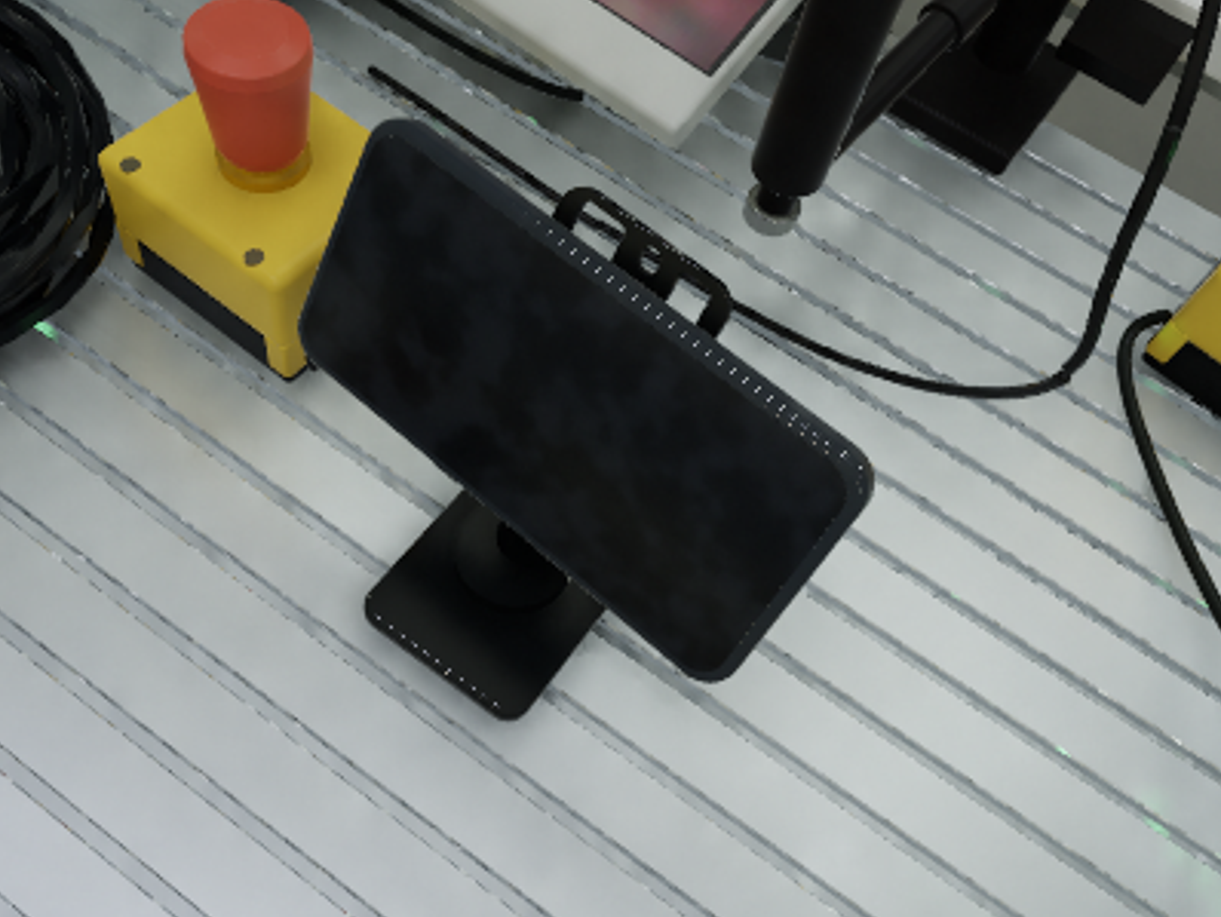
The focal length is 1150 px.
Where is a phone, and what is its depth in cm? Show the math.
Location: (562, 433)
Endpoints: (331, 230), (804, 585)
Apparent size = √((804 - 331)² + (585 - 230)²) = 591 px
Physical size ≈ 14.8 cm
Distance from the camera = focal length · physical size / apparent size = 1150 · 14.8 / 591 = 28.8 cm
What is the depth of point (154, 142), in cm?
34.6
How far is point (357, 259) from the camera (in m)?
0.29
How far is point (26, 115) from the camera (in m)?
0.37
